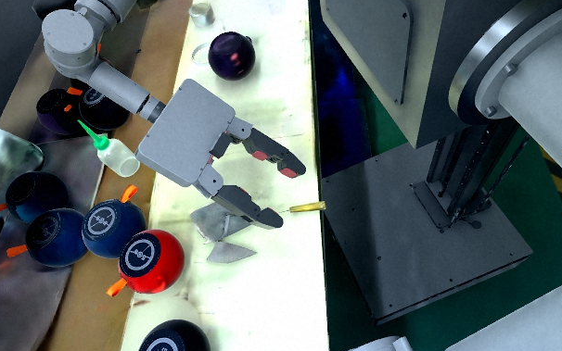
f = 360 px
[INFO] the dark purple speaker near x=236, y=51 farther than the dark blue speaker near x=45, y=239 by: 178 mm
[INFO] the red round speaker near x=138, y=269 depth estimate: 696 mm
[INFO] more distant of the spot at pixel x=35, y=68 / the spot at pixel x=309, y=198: The spot at pixel x=35, y=68
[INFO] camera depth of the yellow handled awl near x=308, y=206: 771 mm
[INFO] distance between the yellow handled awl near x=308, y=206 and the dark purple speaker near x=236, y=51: 464 mm
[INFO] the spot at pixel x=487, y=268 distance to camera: 1082 mm
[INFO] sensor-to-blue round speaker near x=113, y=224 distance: 743 mm
